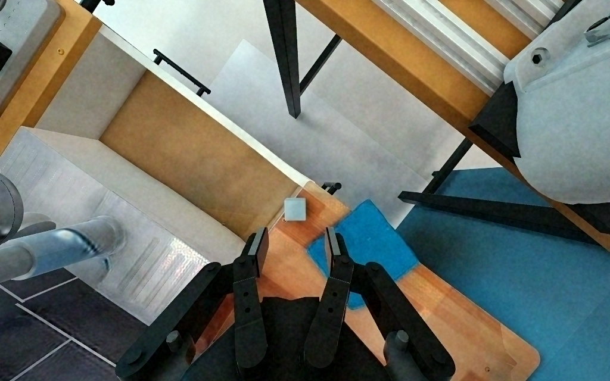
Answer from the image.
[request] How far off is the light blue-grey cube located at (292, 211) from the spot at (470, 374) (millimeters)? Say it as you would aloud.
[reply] Three hundred twenty-three millimetres.
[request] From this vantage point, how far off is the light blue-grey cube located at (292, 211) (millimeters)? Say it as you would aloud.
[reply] Two hundred ten millimetres.
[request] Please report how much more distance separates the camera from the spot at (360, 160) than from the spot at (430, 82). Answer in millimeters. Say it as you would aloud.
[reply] Five hundred sixty-one millimetres.
